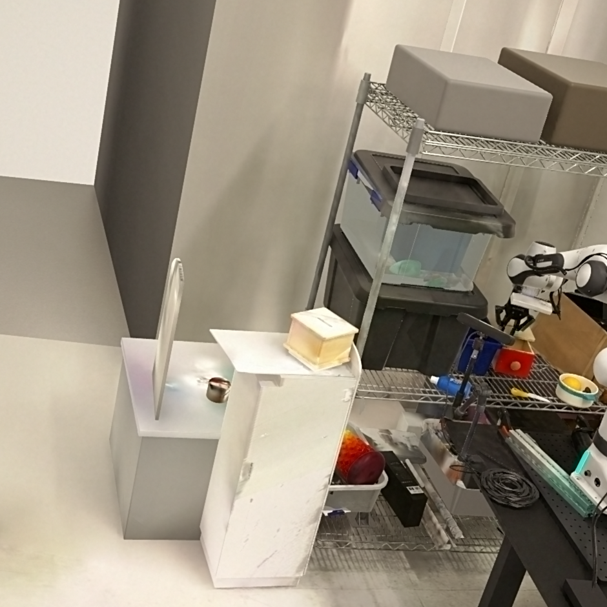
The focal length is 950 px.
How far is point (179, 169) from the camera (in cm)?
376.1
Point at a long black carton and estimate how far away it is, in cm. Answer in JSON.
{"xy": [405, 487], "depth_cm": 334.1}
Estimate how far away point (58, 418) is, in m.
3.794
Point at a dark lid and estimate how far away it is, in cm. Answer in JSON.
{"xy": [458, 219], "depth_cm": 287.9}
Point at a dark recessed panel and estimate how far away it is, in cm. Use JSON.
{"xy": [427, 185], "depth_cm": 310.9}
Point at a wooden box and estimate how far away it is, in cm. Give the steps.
Pixel: (320, 343)
Edge pixels: (292, 320), (349, 357)
Size in pixels = √((349 − 292)² + (357 − 320)²) = 68 px
True size ≈ 21.2 cm
Depth = focal length × true size ÷ size in pixels = 950 × 21.2 ÷ 68 = 296.2 cm
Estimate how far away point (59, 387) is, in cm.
400.3
